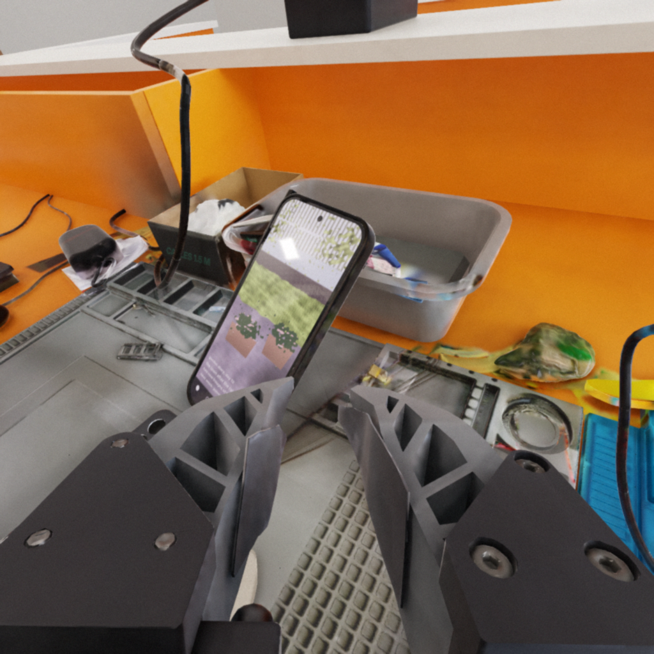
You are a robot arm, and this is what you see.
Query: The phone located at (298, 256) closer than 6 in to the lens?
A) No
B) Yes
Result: A) No
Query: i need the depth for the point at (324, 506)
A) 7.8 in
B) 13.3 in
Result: A) 7.8 in
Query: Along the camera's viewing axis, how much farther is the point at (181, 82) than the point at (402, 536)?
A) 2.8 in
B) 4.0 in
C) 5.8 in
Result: C) 5.8 in
